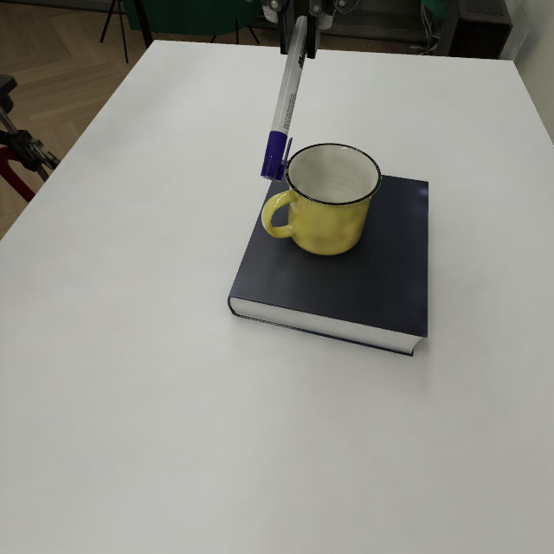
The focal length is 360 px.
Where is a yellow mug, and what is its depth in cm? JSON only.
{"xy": [347, 187], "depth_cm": 42.0}
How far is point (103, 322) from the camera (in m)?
0.413
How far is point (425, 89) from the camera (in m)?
0.701
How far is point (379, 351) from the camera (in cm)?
39.0
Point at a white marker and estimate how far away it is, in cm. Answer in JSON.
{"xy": [288, 76], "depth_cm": 29.2}
